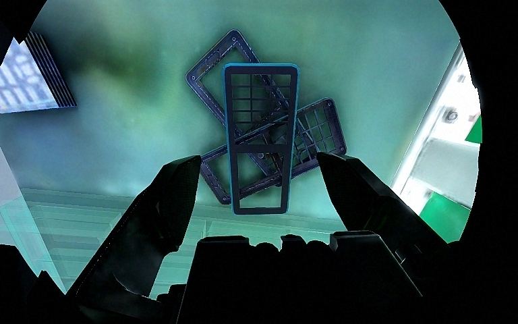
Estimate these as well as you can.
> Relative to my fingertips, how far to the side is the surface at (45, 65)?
left by 15.5 cm
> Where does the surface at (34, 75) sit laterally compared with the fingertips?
left by 16.0 cm
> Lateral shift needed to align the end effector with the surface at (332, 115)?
right by 6.5 cm
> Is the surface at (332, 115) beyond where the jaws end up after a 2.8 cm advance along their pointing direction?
yes
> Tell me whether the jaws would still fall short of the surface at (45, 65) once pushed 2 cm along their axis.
yes
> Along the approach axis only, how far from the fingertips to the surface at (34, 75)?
4.8 cm
